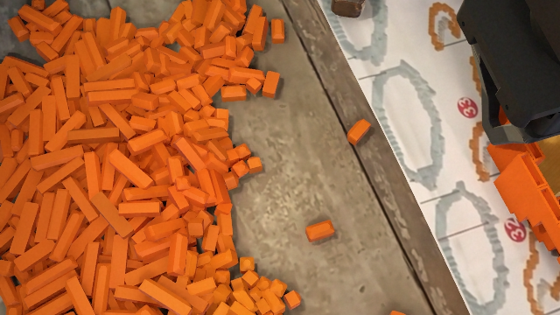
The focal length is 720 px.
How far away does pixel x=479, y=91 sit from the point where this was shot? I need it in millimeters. That's 439 millimeters.
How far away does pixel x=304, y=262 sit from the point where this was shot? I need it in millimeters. That's 389 millimeters.
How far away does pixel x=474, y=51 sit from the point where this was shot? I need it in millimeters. That's 362 millimeters.
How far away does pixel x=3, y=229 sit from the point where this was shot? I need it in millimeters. That's 381 millimeters.
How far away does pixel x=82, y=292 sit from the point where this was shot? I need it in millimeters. That's 358 millimeters.
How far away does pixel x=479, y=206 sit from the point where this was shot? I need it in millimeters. That's 406 millimeters.
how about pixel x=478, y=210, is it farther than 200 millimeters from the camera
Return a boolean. True
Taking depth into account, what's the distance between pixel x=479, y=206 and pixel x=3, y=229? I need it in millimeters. Estimated: 259 millimeters.
